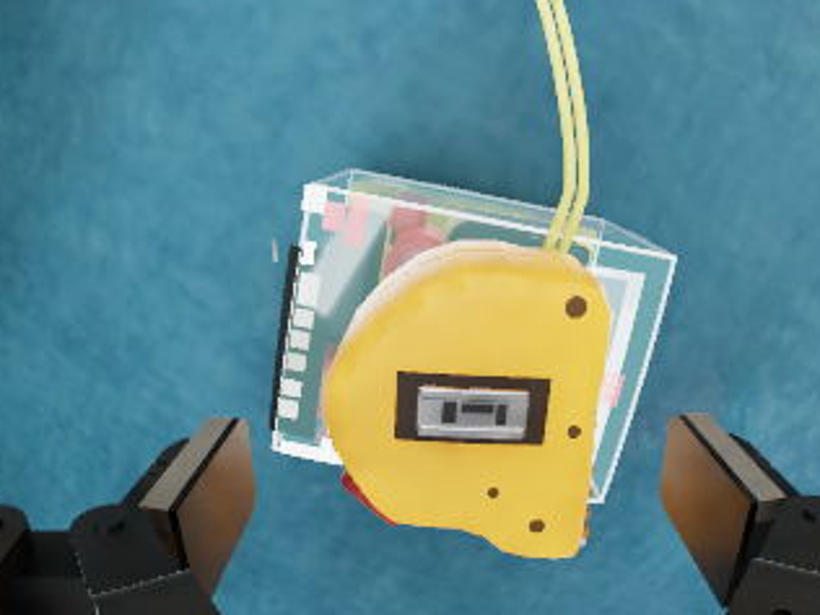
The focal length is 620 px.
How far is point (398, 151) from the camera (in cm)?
25.6
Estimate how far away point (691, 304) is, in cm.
26.4
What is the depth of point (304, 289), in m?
0.163
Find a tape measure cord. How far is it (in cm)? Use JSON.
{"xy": [569, 232], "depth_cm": 15.9}
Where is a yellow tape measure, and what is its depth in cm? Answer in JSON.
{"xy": [473, 330], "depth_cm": 12.9}
